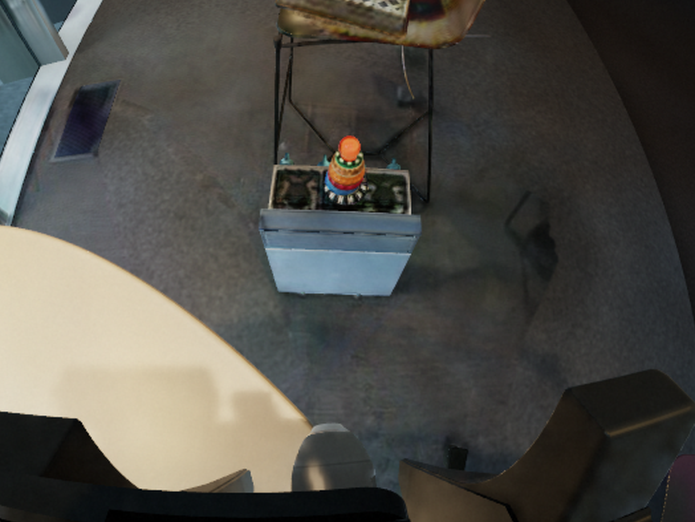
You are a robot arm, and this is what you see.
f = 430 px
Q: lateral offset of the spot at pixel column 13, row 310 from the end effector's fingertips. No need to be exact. Maybe 24 centimeters left.
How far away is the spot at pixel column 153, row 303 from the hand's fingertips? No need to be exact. That's about 18 centimeters.
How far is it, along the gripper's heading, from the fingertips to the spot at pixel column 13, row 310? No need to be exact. Estimated 15 centimeters.
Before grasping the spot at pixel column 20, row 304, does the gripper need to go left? yep
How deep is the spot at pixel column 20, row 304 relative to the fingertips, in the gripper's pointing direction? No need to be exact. Still 15 centimeters.
